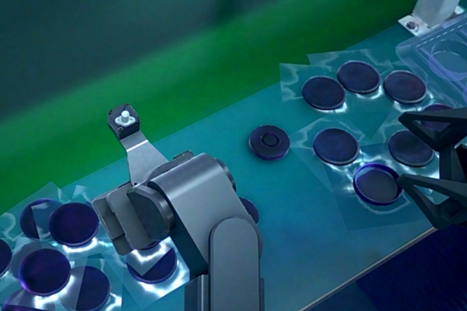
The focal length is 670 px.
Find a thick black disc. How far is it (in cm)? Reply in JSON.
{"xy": [264, 143], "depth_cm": 91.0}
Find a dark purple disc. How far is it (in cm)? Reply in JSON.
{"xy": [29, 277], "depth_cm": 78.4}
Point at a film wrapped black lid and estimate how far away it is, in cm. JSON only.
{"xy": [384, 195], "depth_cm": 88.0}
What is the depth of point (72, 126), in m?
0.93
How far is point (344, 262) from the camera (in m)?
0.83
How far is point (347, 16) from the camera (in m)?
1.06
